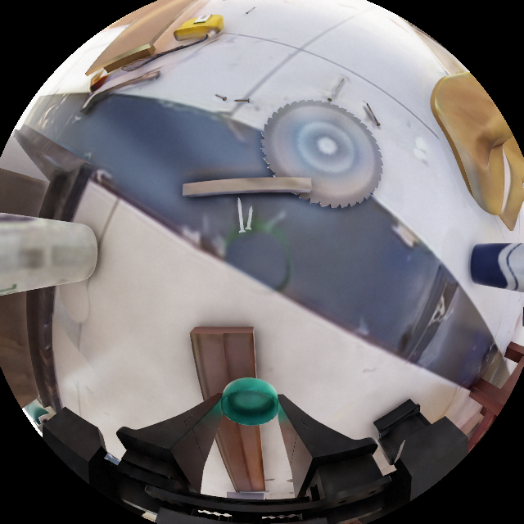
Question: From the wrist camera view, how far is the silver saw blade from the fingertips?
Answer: Roughly 7.8 in.

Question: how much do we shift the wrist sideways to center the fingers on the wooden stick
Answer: Left 0.3 in.

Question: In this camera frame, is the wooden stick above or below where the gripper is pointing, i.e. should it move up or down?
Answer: Up.

